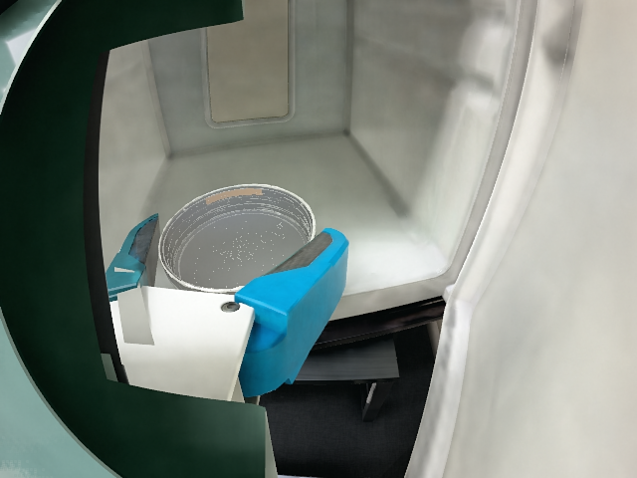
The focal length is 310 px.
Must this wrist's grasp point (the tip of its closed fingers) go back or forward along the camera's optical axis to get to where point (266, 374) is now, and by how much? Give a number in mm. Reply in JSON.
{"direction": "back", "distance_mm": 94}

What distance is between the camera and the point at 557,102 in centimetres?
9.3

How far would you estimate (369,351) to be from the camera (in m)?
0.258

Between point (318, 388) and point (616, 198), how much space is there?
0.408 metres

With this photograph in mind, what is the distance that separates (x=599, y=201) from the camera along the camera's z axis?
0.061 m

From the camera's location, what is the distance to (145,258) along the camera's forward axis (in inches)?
5.42

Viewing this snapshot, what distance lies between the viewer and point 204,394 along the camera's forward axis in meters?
0.074

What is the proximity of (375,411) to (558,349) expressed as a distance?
30.0 centimetres

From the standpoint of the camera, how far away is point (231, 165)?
0.368 m

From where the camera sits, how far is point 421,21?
0.190m

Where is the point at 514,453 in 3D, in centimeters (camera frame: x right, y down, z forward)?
(6.1, 6.6, 6.5)

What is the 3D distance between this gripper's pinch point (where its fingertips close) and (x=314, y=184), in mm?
152

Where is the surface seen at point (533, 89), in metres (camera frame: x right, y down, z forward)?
(0.094, -0.065, 0.099)

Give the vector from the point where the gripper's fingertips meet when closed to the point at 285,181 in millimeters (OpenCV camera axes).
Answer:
(13, -61, 140)

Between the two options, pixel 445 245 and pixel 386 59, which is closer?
pixel 445 245

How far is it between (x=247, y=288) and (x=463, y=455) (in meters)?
0.122

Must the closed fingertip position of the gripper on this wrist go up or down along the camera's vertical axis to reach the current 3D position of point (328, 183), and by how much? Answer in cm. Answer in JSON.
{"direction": "up", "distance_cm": 5.8}

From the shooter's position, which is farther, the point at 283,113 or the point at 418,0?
the point at 283,113

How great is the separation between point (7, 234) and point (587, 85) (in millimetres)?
141

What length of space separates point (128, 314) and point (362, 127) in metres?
0.345

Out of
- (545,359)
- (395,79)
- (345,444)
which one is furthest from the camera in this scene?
(345,444)

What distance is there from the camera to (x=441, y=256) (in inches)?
9.31

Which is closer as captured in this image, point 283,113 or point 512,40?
point 512,40

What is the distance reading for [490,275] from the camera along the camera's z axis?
6.38 inches

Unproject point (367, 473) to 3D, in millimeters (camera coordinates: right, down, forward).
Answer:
(61, 288, 297)

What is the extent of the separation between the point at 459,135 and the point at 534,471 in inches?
7.61

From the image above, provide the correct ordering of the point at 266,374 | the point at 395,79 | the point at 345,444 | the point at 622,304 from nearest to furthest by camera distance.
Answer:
the point at 622,304 < the point at 266,374 < the point at 395,79 < the point at 345,444
